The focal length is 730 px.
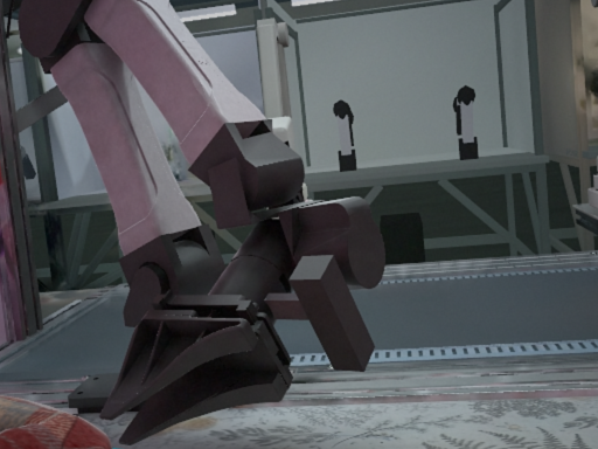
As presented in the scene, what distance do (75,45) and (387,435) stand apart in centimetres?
43.5

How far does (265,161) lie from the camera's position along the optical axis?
1.920 feet

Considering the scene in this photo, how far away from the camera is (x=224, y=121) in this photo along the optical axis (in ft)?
1.920

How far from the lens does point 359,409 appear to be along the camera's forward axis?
2.084 ft

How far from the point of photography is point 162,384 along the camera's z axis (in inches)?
20.15

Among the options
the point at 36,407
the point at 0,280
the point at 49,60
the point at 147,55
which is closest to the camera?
the point at 36,407

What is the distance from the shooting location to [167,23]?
62.8cm

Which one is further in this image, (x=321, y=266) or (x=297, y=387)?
(x=297, y=387)

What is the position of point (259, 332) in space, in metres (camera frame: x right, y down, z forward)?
(-0.027, 0.075, 0.512)

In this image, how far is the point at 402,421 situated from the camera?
60.3 cm

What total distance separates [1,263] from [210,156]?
49.3cm

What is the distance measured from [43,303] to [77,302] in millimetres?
89

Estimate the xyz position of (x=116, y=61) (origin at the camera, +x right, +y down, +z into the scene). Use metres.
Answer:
(-0.173, -0.154, 0.685)

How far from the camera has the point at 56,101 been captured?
3.295ft

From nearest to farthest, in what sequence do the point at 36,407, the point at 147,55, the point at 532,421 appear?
the point at 36,407 → the point at 532,421 → the point at 147,55

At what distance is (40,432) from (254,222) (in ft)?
1.079

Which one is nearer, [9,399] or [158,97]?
[9,399]

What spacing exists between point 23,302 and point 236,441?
1.649ft

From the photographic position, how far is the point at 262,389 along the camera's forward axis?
529 millimetres

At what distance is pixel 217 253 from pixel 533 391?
0.985 ft

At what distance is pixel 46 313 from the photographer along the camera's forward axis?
1136mm

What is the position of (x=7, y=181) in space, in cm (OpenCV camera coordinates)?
(-38.7, -5.7, 95.1)
